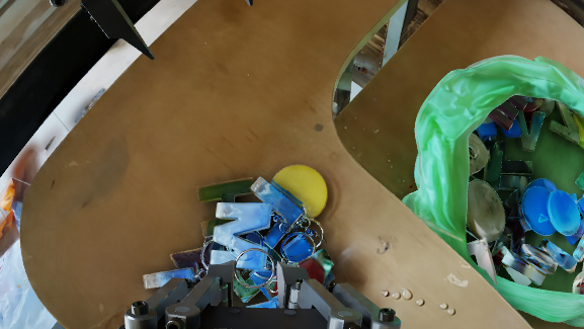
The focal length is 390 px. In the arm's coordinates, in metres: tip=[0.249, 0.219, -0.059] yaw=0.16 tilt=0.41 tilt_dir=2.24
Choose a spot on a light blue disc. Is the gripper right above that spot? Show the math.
Light blue disc: at (564, 207)
Going straight down, the gripper lands at: (263, 268)
Error right in the image ≈ 0.275 m
Error up in the image ≈ 0.056 m
Image right, in the arm's axes = (cos(yaw), sin(yaw)) = (cos(0.16), sin(0.16)) = (0.987, 0.159)
Image up, in the arm's axes = (-sin(yaw), cos(yaw)) = (-0.159, 0.987)
Move = error right · image right + error up · image up = 0.275 · (0.987, 0.159) + 0.056 · (-0.159, 0.987) = (0.263, 0.099) m
Goal = tip + move = (0.249, 0.219) + (0.263, 0.099) = (0.512, 0.318) m
Distance to move = √(0.263² + 0.099²) = 0.281 m
Lined up (within 0.02 m)? 0.281 ≥ 0.02, so no
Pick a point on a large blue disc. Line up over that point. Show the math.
Large blue disc: at (533, 220)
Going straight down, the gripper lands at: (263, 268)
Error right in the image ≈ 0.237 m
Error up in the image ≈ 0.043 m
Image right, in the arm's axes = (cos(yaw), sin(yaw)) = (cos(0.16), sin(0.16)) = (0.987, 0.159)
Image up, in the arm's axes = (-sin(yaw), cos(yaw)) = (-0.159, 0.987)
Move = error right · image right + error up · image up = 0.237 · (0.987, 0.159) + 0.043 · (-0.159, 0.987) = (0.227, 0.080) m
Goal = tip + move = (0.249, 0.219) + (0.227, 0.080) = (0.476, 0.299) m
Distance to move = √(0.227² + 0.080²) = 0.241 m
Lined up already (within 0.02 m)? 0.241 ≥ 0.02, so no
